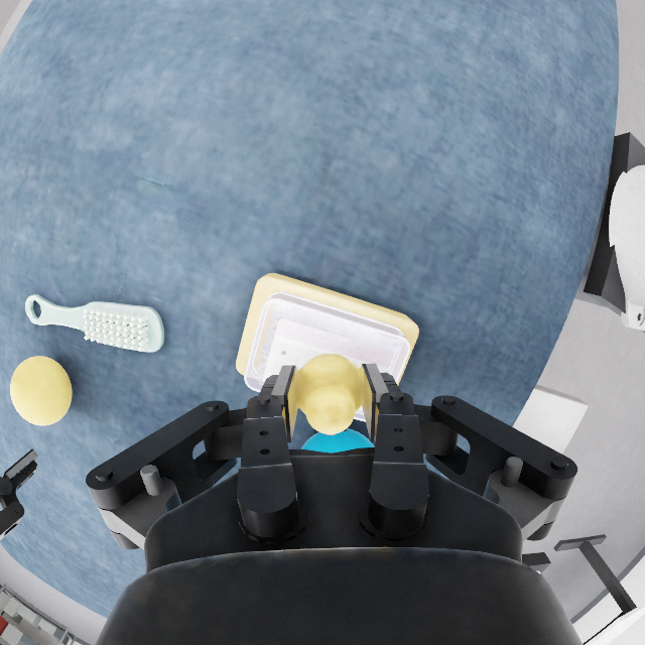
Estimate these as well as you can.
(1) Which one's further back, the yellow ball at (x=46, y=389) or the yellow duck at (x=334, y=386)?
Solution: the yellow ball
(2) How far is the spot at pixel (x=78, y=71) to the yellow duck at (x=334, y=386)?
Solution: 36.0 centimetres
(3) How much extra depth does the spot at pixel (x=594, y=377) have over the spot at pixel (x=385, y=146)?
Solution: 84.3 centimetres
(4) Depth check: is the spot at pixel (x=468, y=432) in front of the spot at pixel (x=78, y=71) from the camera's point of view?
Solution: yes
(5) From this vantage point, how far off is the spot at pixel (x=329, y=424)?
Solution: 13.1 centimetres
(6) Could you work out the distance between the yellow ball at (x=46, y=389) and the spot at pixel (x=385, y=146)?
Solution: 33.1 centimetres
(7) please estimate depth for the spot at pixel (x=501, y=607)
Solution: 1.9 centimetres
